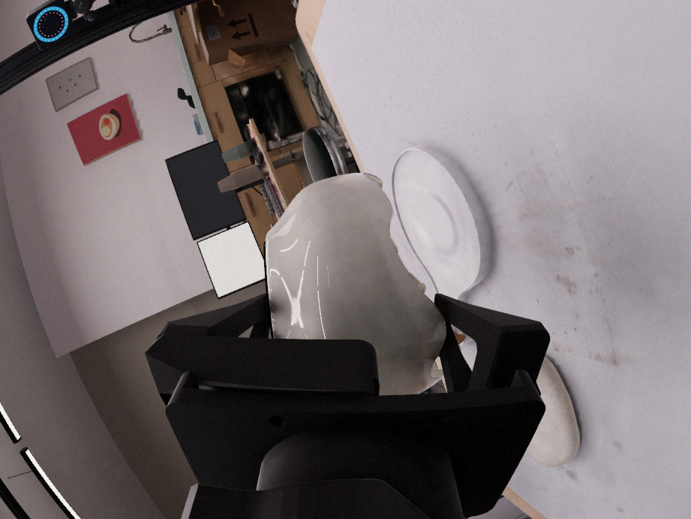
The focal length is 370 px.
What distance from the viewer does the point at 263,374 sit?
9.7 centimetres

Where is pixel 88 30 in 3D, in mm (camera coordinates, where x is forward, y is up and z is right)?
(845, 744, -836)

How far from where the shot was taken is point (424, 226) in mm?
429

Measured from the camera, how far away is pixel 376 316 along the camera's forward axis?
15.2 centimetres

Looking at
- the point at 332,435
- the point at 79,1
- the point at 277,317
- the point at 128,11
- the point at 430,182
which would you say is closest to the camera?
the point at 332,435

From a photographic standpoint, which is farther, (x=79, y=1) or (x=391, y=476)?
(x=79, y=1)

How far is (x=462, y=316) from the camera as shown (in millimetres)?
143

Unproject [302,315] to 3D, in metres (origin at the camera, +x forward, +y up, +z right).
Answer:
(0.162, -0.025, -0.019)

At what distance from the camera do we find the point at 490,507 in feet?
0.353

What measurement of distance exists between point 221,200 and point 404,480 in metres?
1.980

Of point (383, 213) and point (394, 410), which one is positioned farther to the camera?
point (383, 213)

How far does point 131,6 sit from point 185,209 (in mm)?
1131

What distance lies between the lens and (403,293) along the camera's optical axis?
15.3 centimetres

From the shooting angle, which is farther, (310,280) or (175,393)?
(310,280)

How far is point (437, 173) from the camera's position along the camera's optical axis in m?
0.354

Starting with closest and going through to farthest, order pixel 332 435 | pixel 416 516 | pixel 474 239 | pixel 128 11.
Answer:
pixel 416 516
pixel 332 435
pixel 474 239
pixel 128 11

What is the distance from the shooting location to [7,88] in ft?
2.719

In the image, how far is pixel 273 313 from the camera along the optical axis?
0.174m

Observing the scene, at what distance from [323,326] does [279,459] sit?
0.076 metres

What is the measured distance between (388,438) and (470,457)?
3.1 cm

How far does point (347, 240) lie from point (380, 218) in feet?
0.059

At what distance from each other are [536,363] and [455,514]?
6.5 centimetres

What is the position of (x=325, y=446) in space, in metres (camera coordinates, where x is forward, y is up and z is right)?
(0.079, -0.044, -0.005)
